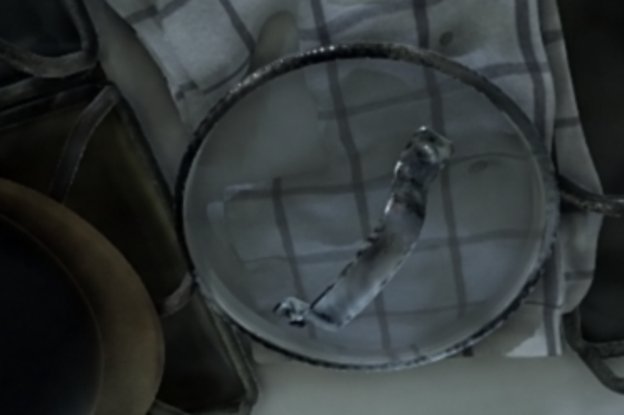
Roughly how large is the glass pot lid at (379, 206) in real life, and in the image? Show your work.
Physical span ≈ 16.6 cm
Edge pixels: (173, 206), (560, 206)
Apparent span = 560 - 173 = 387 px
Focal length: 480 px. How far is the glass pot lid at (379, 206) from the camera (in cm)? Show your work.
Depth = focal length · physical span / apparent span = 480 · 16.6 / 387 = 20.6 cm
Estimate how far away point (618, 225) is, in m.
0.240
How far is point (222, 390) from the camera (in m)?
0.303
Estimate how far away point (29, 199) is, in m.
0.209
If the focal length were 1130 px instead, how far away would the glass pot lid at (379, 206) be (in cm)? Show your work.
Depth = focal length · physical span / apparent span = 1130 · 16.6 / 387 = 48.5 cm
